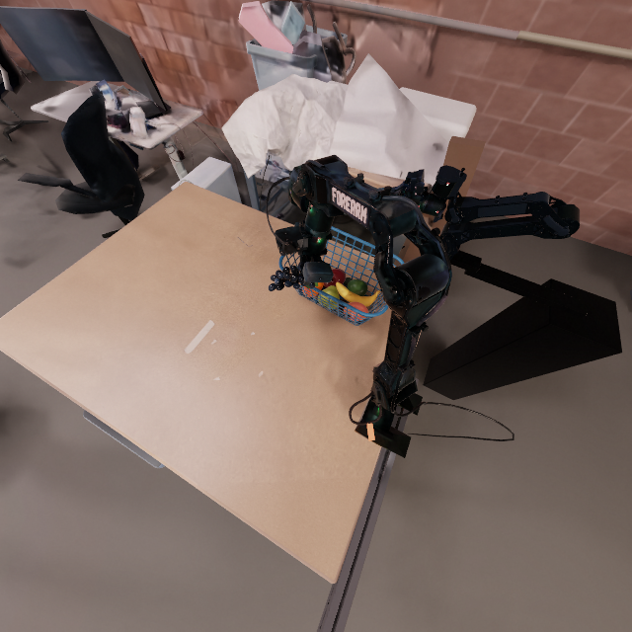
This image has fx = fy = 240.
(1) Which of the spot at pixel (180, 353) and the blue plastic basket at (340, 302) is at the front, depth-wise?
Solution: The blue plastic basket at (340, 302)
(2) From the camera's point of view, is the spot at pixel (292, 434) or the spot at pixel (441, 446) farther away?
Solution: The spot at pixel (441, 446)
(3) which of the black grapes at (296, 277) and the spot at pixel (282, 309) does the camera see from farther away
Solution: The spot at pixel (282, 309)
(4) Depth to the spot at pixel (265, 608), please. Round it.
Solution: 113 cm
(5) How distant is the black grapes at (296, 277) from the blue plastic basket at (340, 302)? Round it.
Solution: 14 cm
(6) The spot at pixel (206, 237) vs the spot at pixel (382, 558), which is nearer the lens?
Solution: The spot at pixel (206, 237)
(7) Could you work out the distance between the spot at pixel (282, 309) and the spot at pixel (265, 608)? Round it.
Solution: 146 cm
